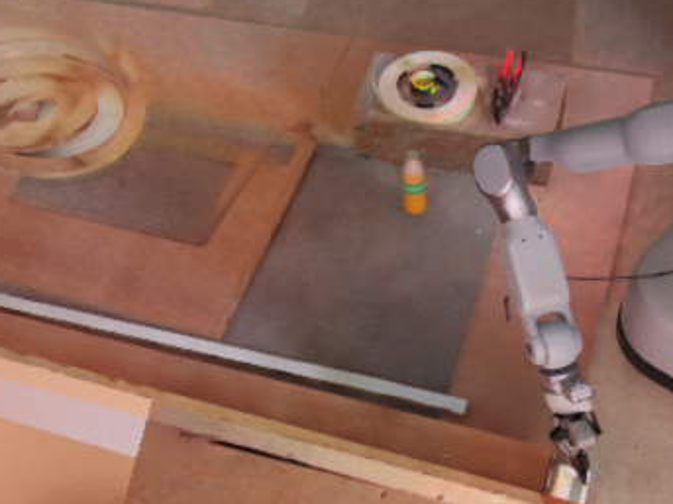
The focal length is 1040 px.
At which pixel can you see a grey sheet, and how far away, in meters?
(358, 310), 2.510 meters

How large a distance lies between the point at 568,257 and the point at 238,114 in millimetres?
1050

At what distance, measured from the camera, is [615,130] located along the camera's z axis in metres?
1.86

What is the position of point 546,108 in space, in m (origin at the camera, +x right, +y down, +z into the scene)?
(0.528, -0.361, 2.652)

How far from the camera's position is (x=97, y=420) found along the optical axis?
6.868ft

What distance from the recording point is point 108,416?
208.9 centimetres

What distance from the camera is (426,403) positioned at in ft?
7.57

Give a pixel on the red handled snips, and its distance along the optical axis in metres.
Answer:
(507, 97), 2.673 metres

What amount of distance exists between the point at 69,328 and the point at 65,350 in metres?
0.13

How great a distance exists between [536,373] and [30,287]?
1281mm

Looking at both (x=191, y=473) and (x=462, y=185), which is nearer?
(x=191, y=473)

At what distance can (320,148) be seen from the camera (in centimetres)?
290.1

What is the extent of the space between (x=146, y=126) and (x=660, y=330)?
1576mm

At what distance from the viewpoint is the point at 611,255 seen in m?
2.56

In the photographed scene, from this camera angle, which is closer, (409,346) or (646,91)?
(409,346)

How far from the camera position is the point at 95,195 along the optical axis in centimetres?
284.7

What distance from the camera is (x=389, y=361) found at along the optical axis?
2.41m

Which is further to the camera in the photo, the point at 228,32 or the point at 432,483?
the point at 228,32

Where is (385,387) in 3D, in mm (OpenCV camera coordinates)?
(110, 306, 2341)

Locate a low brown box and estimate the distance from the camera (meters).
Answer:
(383,128), 2.741 meters
